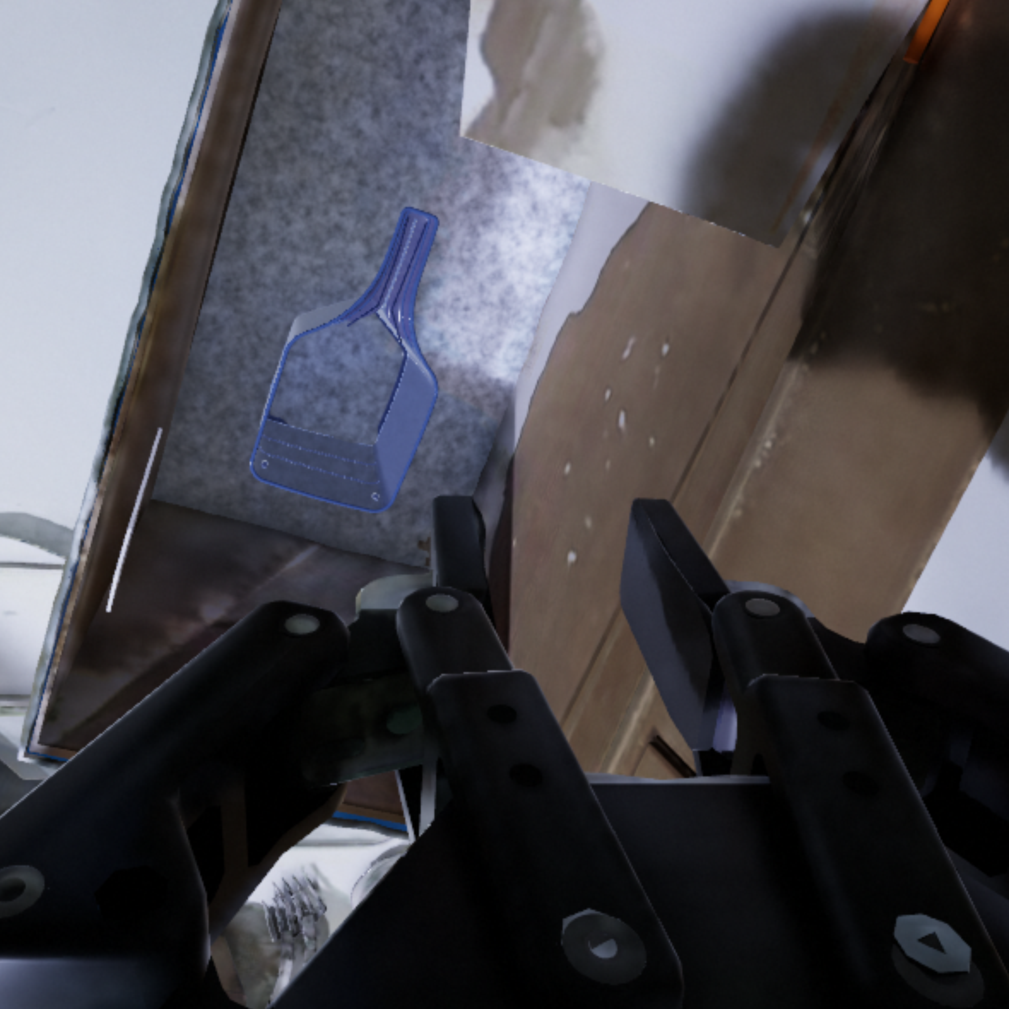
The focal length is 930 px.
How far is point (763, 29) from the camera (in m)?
0.202
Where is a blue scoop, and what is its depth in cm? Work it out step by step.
Pixel: (409, 401)
Edge pixels: (318, 499), (414, 208)
Size in pixels = sqrt((414 - 318)**2 + (499 - 208)**2) = 306 px
Actual size ~ 12.9 cm
Depth = focal length * actual size / size in pixels = 930 * 12.9 / 306 = 39.2 cm
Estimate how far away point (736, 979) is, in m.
0.073
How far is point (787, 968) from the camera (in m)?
0.074
